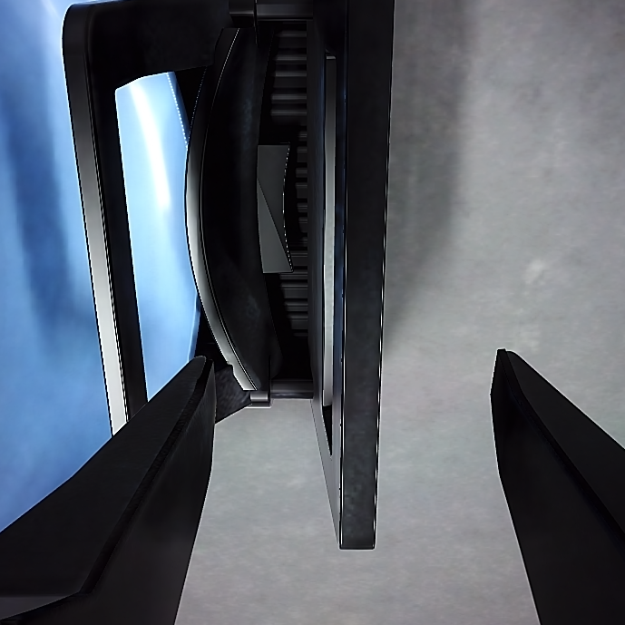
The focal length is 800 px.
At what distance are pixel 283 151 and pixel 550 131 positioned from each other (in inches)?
2.86

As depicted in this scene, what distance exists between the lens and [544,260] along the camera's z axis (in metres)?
0.228

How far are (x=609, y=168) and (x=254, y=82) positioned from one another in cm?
10.0

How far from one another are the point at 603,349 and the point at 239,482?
12.2 centimetres

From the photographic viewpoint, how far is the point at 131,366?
16.2cm

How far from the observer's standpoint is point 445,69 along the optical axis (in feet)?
0.680

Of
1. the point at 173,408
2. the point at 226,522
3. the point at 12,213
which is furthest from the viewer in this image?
the point at 226,522

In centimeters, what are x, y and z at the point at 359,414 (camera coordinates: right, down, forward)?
(0.9, 2.0, 15.8)

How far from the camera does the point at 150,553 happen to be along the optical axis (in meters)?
0.100

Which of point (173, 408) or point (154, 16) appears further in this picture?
point (154, 16)

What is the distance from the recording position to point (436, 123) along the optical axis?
213 mm

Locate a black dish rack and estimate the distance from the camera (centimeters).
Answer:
[305,208], 21.7 centimeters

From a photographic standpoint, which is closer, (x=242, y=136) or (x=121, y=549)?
(x=121, y=549)

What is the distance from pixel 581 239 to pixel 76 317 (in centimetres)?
14.1

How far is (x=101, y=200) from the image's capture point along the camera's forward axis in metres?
0.143

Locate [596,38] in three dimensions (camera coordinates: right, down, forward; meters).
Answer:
(0.073, -0.071, 0.203)

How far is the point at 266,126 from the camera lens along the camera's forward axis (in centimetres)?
20.9

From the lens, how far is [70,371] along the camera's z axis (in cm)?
20.9
